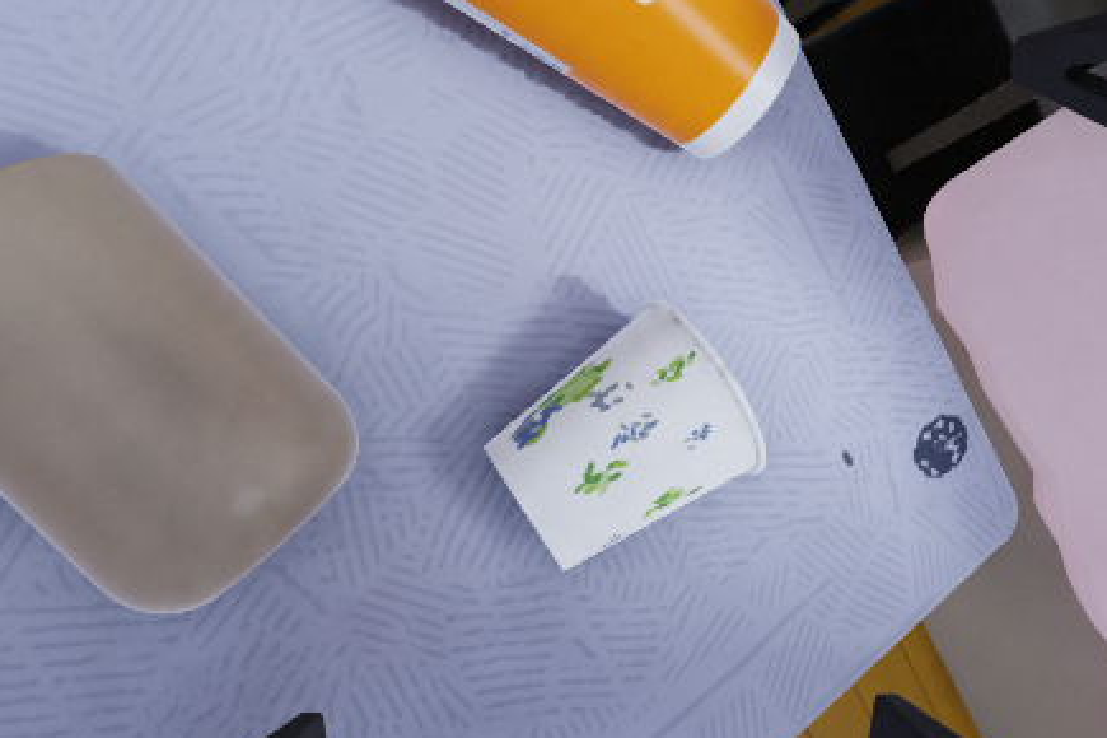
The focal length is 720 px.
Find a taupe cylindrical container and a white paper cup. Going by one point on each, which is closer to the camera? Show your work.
Taupe cylindrical container: at (41, 339), depth ≈ 16.1 cm
White paper cup: at (563, 466), depth ≈ 22.9 cm
Depths: 16.1 < 22.9
Closer: taupe cylindrical container
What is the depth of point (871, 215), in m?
0.34
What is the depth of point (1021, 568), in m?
1.03
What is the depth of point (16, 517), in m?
0.22
